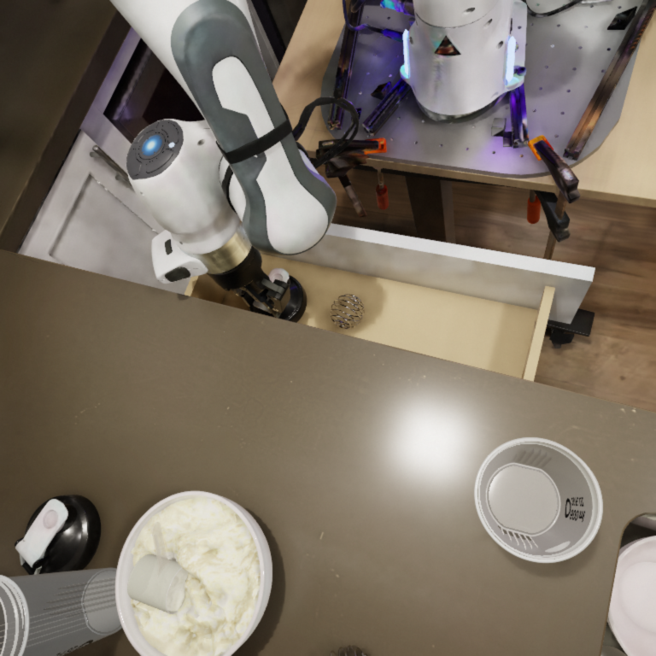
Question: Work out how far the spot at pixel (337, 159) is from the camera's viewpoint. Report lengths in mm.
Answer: 851 mm

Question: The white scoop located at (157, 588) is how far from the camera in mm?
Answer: 505 mm

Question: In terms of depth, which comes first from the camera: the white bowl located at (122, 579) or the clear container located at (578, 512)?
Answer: The clear container

